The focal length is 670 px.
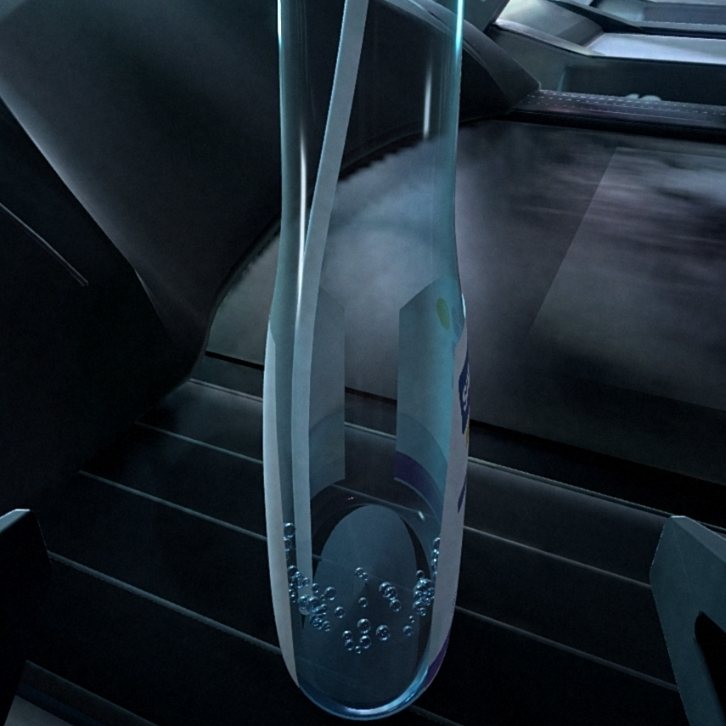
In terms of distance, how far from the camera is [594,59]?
131.7 cm

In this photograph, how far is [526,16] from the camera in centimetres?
157.5

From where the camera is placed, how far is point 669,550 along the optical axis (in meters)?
0.10

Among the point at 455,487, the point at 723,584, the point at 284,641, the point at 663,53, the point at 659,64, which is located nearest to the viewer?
the point at 723,584

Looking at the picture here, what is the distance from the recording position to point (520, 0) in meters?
1.71

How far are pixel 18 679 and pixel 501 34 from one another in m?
1.48

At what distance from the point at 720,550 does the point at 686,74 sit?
55.51 inches

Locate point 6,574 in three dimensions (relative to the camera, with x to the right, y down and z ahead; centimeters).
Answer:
(-5.1, 3.0, 9.7)

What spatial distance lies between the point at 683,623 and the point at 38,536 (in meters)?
0.10

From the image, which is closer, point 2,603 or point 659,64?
point 2,603

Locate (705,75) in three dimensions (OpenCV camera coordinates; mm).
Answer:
(634, -533, 1247)

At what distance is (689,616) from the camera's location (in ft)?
0.32

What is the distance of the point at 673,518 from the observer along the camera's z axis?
104mm

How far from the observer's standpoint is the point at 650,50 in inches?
61.64

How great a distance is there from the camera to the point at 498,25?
1358 mm

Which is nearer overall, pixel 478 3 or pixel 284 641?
pixel 284 641

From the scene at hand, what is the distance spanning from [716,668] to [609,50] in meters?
1.73
